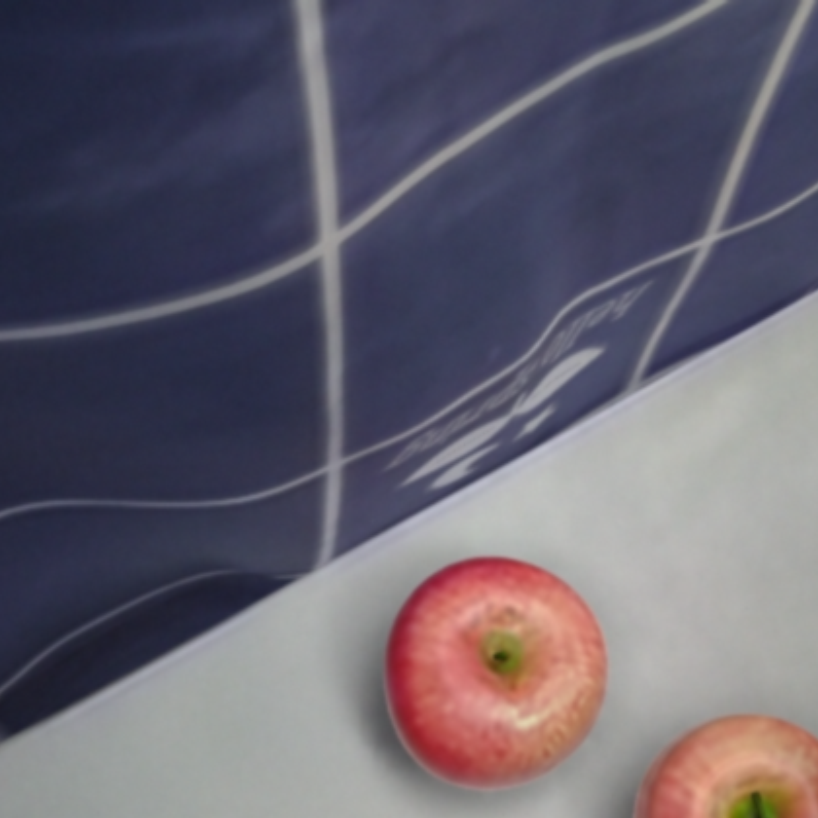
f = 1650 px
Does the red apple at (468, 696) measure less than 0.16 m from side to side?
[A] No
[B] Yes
[B]
